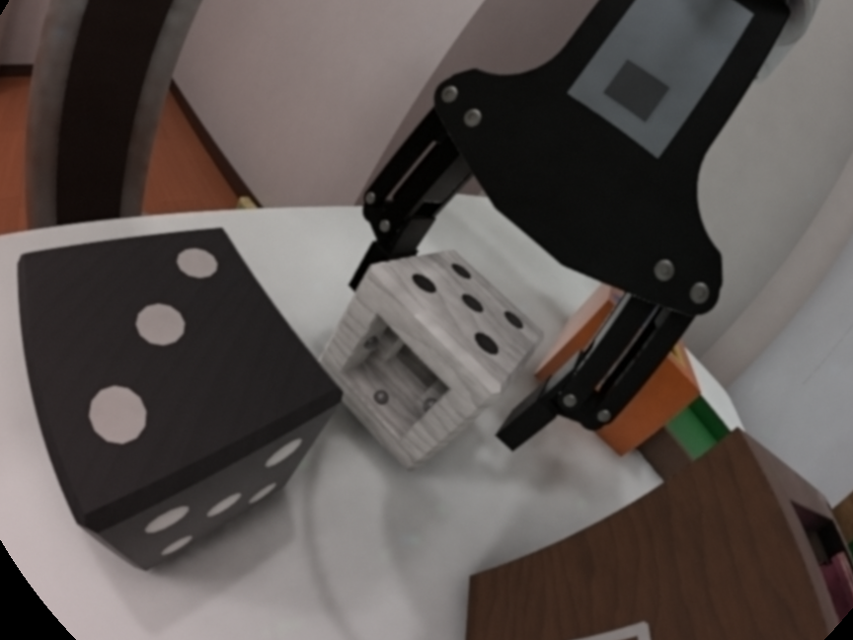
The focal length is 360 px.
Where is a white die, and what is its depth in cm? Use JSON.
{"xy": [413, 366], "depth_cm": 11.7}
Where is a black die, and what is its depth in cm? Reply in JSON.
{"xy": [178, 380], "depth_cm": 3.8}
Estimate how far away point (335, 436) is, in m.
0.099
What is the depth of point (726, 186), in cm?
57.3
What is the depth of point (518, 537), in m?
0.101
